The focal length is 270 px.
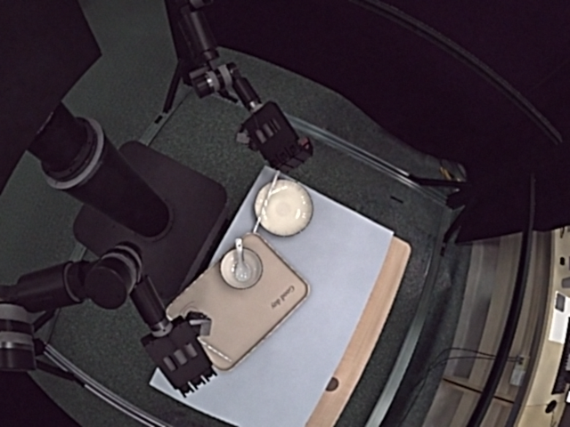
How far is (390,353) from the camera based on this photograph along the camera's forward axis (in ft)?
4.569

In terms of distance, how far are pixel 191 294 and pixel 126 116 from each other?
1451mm

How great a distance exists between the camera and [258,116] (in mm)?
714

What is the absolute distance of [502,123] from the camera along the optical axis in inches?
49.11

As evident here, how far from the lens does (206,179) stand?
3.627ft

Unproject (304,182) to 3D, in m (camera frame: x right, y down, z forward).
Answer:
(0.112, -0.180, 1.594)

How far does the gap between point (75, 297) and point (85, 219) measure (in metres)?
0.830

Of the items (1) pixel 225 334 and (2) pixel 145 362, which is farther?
(2) pixel 145 362

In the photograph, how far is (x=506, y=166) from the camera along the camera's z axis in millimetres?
1146

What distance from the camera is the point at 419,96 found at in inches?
54.27

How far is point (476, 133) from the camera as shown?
1411mm

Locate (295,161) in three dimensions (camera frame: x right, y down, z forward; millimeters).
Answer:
(28, -142, 740)

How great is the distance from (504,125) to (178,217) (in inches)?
74.35

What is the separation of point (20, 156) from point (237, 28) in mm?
1778

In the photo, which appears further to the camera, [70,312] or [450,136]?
[450,136]

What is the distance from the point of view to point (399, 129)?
5.570 feet

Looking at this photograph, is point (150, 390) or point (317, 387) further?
point (150, 390)
